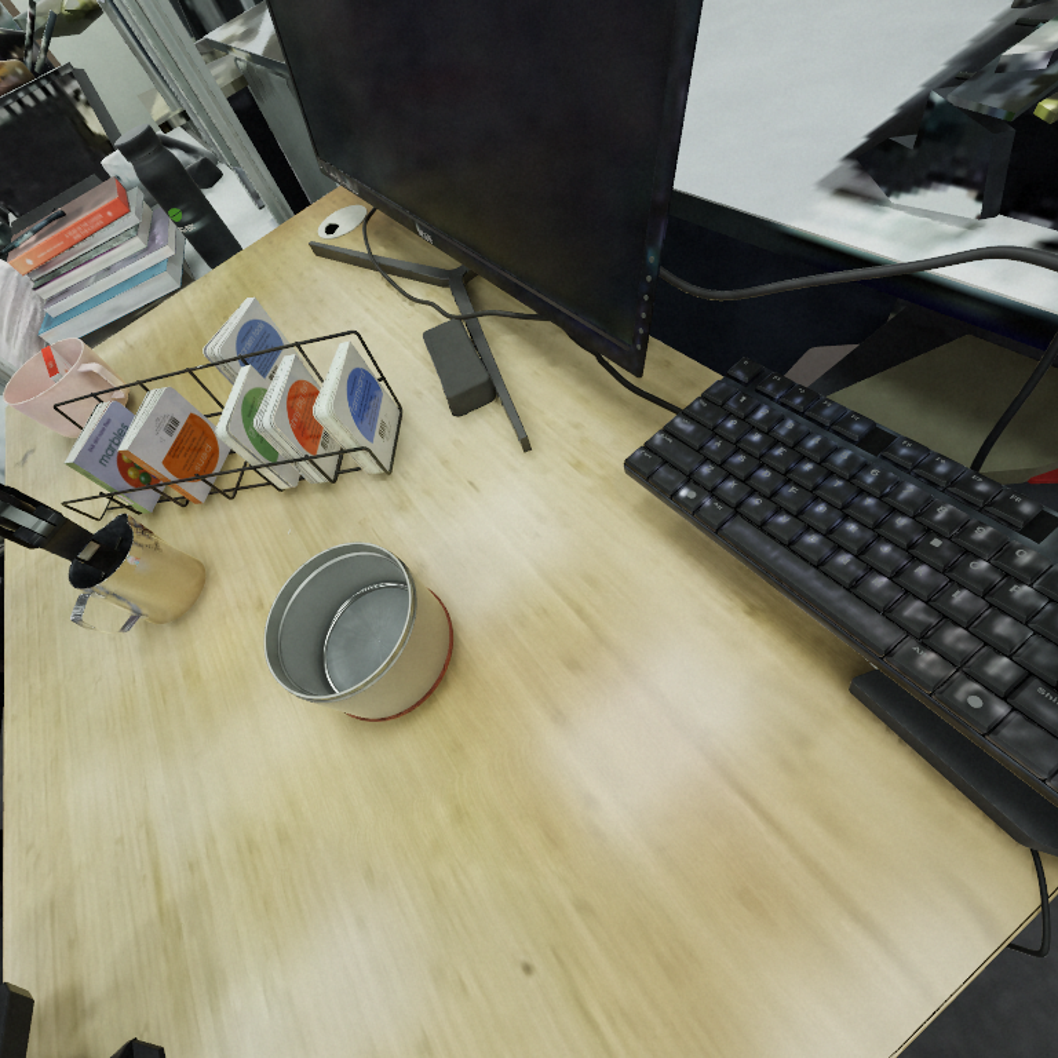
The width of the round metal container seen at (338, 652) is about 0.138 m.
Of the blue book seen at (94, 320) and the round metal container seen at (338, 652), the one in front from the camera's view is the round metal container.
